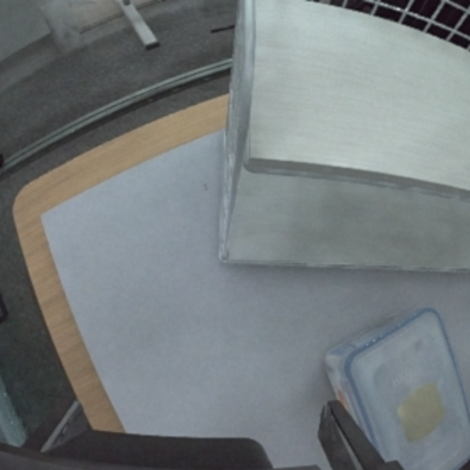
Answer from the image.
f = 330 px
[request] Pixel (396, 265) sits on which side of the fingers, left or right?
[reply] Right
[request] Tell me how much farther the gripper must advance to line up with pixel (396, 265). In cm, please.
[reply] Approx. 23.7 centimeters
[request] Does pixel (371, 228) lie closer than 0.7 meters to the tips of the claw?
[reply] Yes
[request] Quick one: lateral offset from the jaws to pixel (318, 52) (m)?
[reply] 0.067 meters to the right
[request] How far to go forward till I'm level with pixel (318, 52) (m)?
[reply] Approx. 0.090 meters
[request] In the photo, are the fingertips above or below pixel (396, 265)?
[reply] Below
